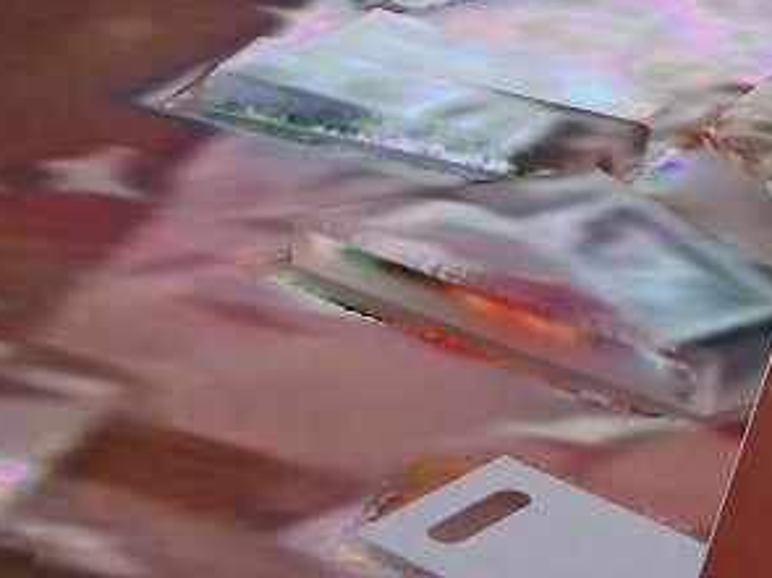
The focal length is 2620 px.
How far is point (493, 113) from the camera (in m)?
0.653
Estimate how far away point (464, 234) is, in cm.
57.1
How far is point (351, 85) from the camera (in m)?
0.667
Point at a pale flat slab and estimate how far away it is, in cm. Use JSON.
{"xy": [440, 119], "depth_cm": 64.8}
